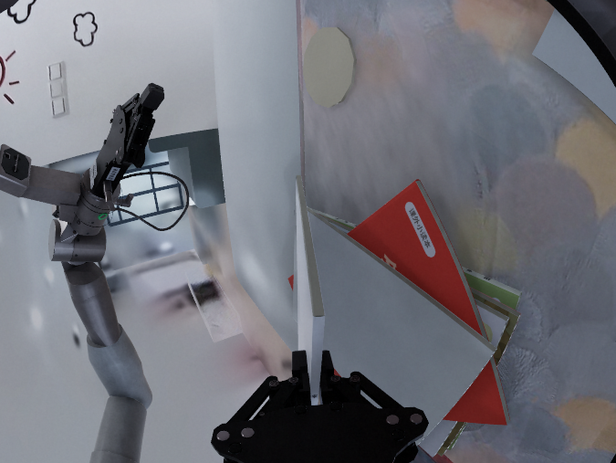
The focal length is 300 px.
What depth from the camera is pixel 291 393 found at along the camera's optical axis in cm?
12.8

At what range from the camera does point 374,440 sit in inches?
3.71

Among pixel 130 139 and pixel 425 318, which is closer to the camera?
pixel 425 318

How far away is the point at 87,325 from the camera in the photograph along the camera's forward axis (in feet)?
1.163

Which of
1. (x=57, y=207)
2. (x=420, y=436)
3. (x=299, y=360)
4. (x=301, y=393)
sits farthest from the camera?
(x=57, y=207)

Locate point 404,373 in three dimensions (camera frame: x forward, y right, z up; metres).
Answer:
(0.206, 0.077, -0.110)

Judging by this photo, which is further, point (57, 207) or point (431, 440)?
point (57, 207)

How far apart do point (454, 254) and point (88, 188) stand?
0.367m

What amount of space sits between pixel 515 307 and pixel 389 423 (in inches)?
3.96

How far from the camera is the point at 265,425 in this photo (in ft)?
0.344

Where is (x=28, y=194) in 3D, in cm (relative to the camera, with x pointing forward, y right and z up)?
(22.3, -30.7, 4.4)

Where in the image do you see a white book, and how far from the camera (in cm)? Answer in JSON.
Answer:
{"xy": [307, 255], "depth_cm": 14.6}

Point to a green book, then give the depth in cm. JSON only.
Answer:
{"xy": [506, 295], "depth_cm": 14.4}

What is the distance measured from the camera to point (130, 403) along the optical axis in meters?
0.404

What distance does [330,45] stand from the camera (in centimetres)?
21.9

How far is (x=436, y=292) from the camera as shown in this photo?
0.174 m

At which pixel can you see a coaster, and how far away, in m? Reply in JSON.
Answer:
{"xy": [322, 62], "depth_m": 0.235}

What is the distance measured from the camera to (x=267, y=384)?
133 mm

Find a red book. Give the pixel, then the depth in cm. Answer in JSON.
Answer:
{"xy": [429, 261], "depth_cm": 17.4}

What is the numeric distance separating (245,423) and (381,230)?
152mm

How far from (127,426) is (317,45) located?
603 mm
